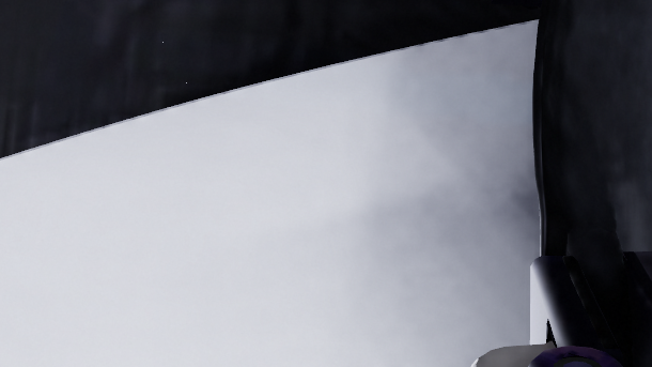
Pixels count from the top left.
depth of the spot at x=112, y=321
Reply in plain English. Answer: The depth of the spot at x=112, y=321 is 10.0 inches.
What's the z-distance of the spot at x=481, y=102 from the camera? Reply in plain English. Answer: Measured from the camera, the spot at x=481, y=102 is 9.9 inches away.
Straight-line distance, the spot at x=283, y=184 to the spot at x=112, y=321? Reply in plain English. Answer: The direct distance between the spot at x=283, y=184 and the spot at x=112, y=321 works out to 2.0 inches.
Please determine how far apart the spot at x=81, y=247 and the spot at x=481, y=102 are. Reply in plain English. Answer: The spot at x=481, y=102 lies at a distance from the spot at x=81, y=247 of about 3.9 inches.
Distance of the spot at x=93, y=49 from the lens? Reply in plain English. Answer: The range from the camera to the spot at x=93, y=49 is 39.8 inches.
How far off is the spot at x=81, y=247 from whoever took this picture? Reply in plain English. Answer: The depth of the spot at x=81, y=247 is 10.1 inches.
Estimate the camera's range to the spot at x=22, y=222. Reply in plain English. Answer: Looking through the camera, the spot at x=22, y=222 is about 10.1 inches away.
